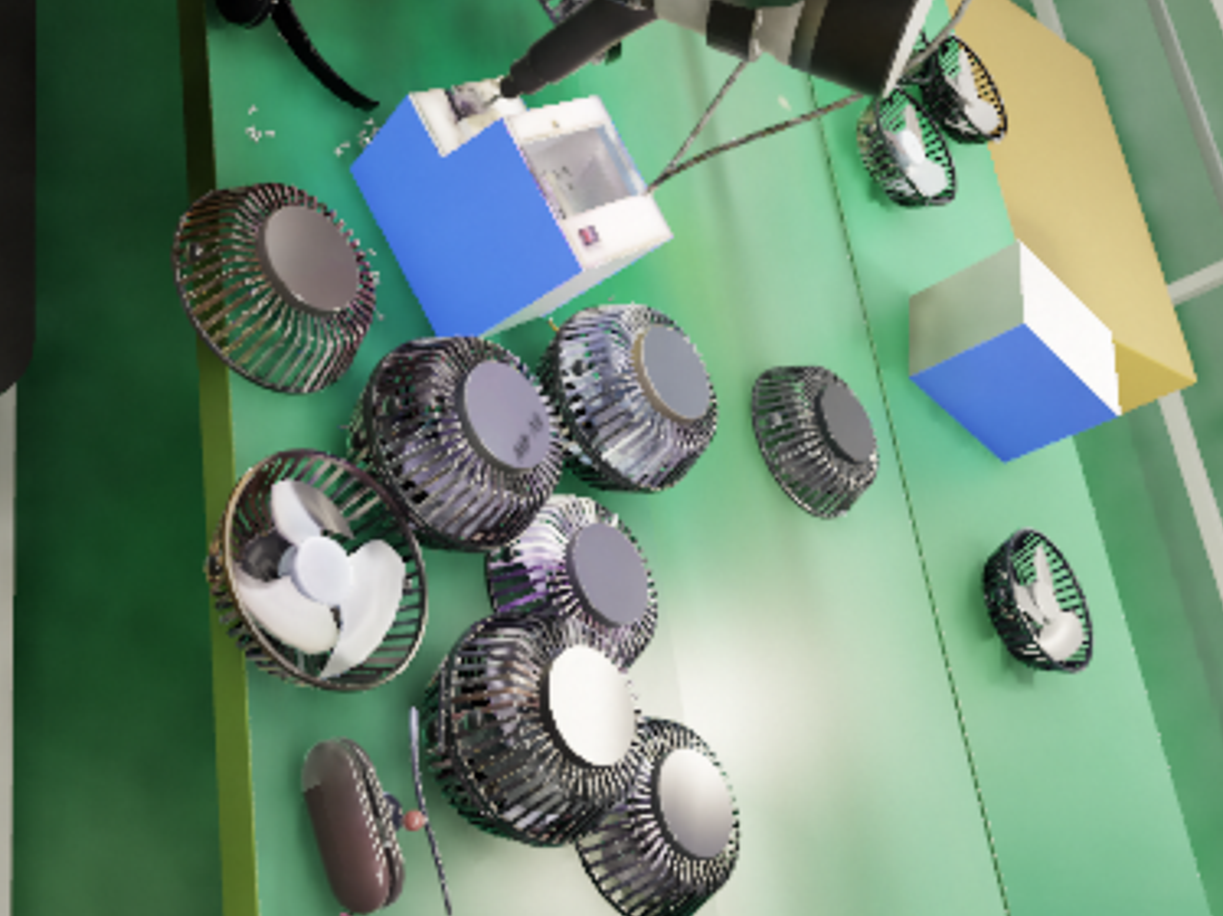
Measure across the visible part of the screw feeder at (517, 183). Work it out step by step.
Real span ≈ 18.1 cm
Endpoints: (392, 250), (617, 130)
Span in pixels = √((617 − 392)² + (250 − 130)²) = 255 px
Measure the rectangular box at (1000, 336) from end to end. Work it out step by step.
Real span ≈ 20.1 cm
Endpoints: (967, 268), (1053, 441)
Span in pixels = √((1053 − 967)² + (441 − 268)²) = 193 px
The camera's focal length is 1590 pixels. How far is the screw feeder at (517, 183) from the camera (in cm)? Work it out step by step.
Depth = focal length × real span / span in pixels = 1590 × 18.1 / 255 = 112.9 cm
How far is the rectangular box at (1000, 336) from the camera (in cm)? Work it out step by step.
Depth = focal length × real span / span in pixels = 1590 × 20.1 / 193 = 165.6 cm
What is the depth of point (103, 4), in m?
2.09
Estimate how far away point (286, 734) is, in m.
0.91
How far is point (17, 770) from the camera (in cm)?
159.9
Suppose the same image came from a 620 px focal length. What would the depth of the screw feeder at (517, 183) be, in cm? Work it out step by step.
Depth = focal length × real span / span in pixels = 620 × 18.1 / 255 = 44.0 cm
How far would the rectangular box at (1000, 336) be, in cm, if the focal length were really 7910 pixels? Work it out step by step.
Depth = focal length × real span / span in pixels = 7910 × 20.1 / 193 = 823.8 cm
